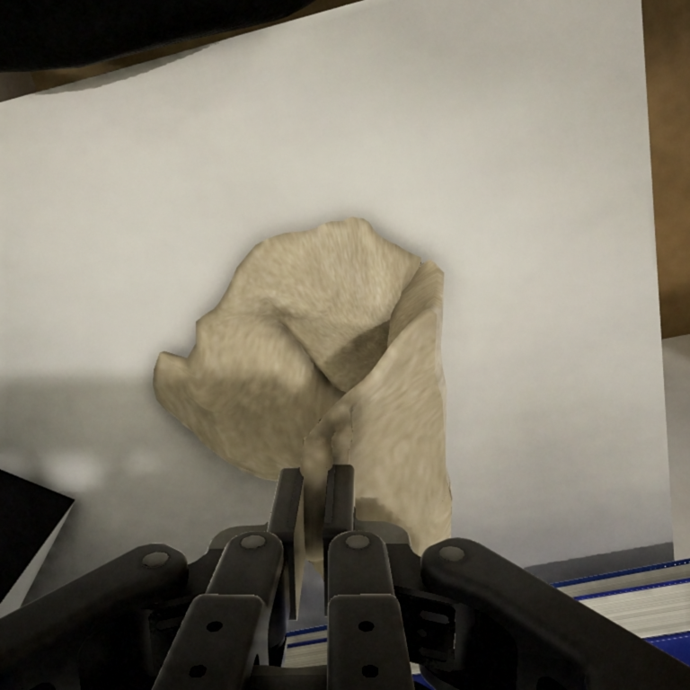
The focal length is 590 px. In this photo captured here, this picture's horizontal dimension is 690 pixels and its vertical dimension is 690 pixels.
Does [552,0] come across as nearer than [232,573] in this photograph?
No

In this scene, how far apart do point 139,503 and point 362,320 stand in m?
0.155

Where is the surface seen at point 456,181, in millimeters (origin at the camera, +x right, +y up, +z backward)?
(45, 66, -239)

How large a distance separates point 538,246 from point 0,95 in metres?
0.814

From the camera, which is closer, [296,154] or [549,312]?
[296,154]

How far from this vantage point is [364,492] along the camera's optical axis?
0.177 m

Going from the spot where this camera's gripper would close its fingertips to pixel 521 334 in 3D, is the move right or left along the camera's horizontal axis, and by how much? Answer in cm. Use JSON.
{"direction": "right", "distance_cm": 8.5}

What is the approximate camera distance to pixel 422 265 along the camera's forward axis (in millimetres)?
239

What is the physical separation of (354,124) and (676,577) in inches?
9.68

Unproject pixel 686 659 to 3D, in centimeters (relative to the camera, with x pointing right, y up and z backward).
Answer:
(13.3, -12.2, -23.2)

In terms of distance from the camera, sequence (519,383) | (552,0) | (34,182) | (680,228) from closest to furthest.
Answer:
(552,0) < (34,182) < (519,383) < (680,228)

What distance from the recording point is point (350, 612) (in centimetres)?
9.4

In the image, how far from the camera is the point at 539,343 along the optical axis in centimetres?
26.4

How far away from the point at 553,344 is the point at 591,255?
4.1 cm

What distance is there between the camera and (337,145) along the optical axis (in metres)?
0.235

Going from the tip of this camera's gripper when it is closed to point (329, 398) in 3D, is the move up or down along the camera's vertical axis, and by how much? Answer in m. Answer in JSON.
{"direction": "up", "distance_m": 0.021}

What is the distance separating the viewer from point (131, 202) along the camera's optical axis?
24.4 cm

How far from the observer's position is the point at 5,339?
0.266 metres

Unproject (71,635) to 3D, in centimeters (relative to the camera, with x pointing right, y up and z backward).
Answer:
(-4.5, -4.8, -9.9)

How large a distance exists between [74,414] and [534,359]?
0.702ft

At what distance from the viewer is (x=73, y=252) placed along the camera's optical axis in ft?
0.826

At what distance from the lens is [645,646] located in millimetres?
90

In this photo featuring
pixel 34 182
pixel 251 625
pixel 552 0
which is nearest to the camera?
pixel 251 625

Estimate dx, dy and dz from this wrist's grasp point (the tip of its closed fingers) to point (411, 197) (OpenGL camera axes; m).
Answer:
(0.035, 0.103, -0.075)

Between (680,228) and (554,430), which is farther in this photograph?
(680,228)

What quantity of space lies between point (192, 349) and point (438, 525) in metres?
0.130

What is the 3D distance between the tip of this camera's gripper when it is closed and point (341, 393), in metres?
0.090
